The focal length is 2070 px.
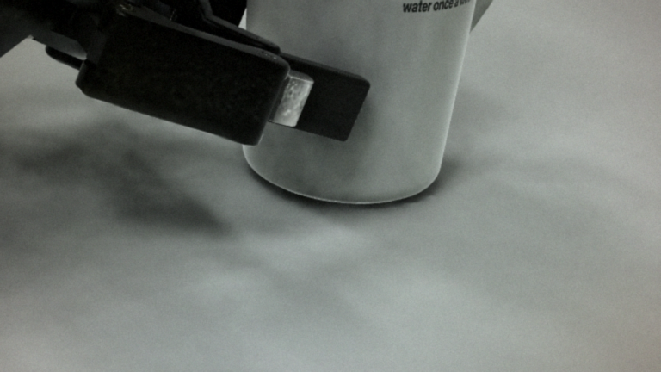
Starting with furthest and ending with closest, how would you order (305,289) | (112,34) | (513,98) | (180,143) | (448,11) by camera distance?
(513,98) → (180,143) → (448,11) → (305,289) → (112,34)

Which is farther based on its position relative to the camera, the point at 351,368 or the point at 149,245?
the point at 149,245

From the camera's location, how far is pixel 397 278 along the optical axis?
64.8 cm

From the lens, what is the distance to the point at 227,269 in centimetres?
64.1

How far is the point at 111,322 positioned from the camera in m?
0.599

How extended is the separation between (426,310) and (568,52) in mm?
275

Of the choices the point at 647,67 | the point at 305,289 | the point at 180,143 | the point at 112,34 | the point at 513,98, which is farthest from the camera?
the point at 647,67

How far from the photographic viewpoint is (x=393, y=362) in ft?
1.951

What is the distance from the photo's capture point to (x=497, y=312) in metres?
0.634

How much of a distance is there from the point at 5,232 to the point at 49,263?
0.085ft

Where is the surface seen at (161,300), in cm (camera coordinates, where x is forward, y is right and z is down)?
(61.5, -5.0, 3.4)

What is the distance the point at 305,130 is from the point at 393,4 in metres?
0.050

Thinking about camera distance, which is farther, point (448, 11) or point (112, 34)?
point (448, 11)

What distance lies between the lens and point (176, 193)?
0.692m

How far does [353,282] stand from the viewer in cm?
64.2

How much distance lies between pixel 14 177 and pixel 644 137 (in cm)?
24.8

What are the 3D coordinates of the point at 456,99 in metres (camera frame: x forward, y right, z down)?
(0.808, 0.049, -0.034)

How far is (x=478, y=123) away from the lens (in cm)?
78.5

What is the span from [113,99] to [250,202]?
0.355ft

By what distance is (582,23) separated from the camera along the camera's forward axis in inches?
36.12

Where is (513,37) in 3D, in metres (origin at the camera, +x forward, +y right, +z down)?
(0.888, 0.079, -0.064)

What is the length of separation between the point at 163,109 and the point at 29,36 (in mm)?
49

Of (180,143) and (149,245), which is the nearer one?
(149,245)
